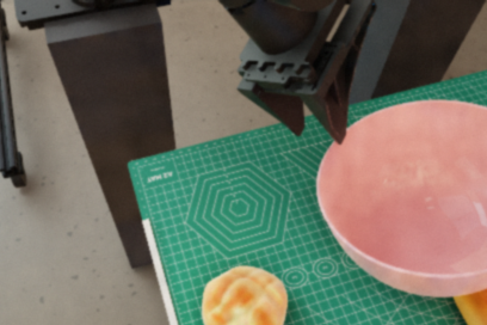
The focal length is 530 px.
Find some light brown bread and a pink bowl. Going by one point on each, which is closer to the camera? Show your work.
Light brown bread: at (257, 302), depth: about 45.7 cm
Pink bowl: at (470, 189), depth: about 53.0 cm
Comparison: 45.7 < 53.0
Closer to the camera: light brown bread
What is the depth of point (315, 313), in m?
0.500
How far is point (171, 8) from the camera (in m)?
1.746
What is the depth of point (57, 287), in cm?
125.1
